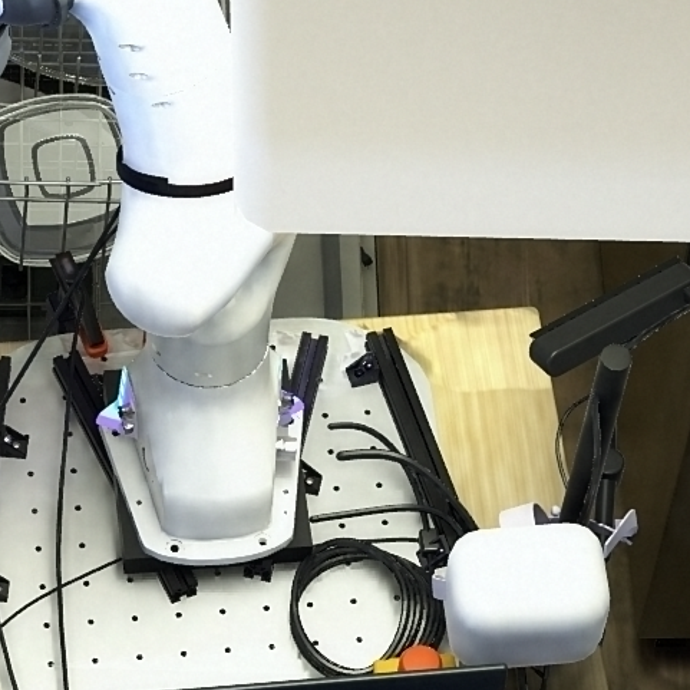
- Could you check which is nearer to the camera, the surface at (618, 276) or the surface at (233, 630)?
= surface at (233, 630)
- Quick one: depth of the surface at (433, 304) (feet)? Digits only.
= 17.0
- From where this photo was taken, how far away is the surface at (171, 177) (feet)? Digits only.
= 12.1
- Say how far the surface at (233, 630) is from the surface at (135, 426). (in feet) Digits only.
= 0.7
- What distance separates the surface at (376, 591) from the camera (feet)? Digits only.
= 13.3
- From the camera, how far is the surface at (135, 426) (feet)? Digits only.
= 13.1
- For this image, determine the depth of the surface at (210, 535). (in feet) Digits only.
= 13.1
